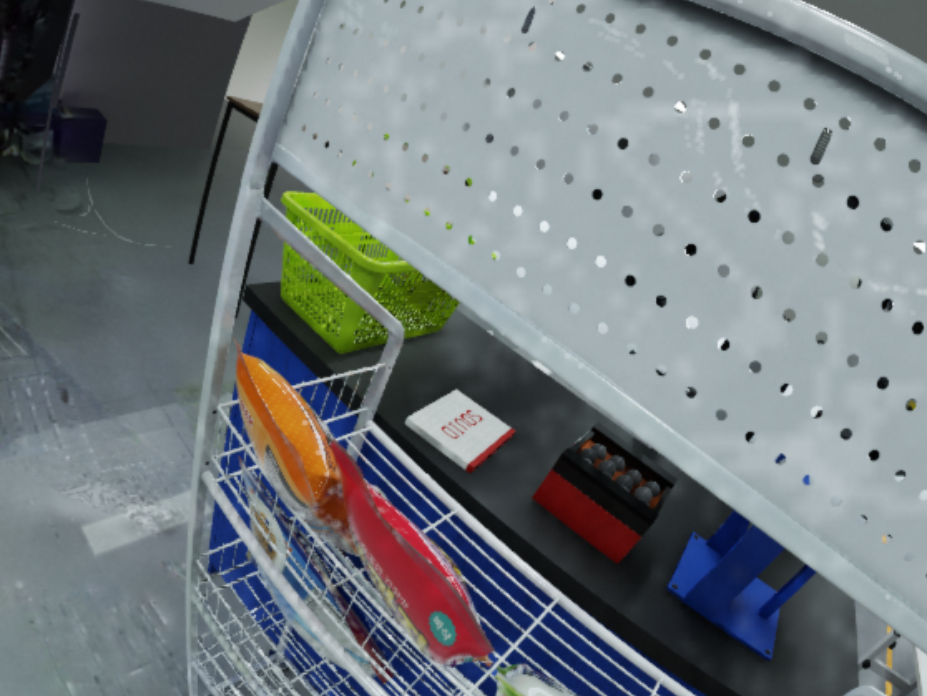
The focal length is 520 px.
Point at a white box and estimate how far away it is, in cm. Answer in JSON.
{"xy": [484, 431], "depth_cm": 76.3}
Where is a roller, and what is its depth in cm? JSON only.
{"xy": [740, 613], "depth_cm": 57.7}
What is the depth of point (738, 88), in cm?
17.7
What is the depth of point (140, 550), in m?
1.141
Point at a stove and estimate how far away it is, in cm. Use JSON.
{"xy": [587, 499], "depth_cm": 63.1}
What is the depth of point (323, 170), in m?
0.322
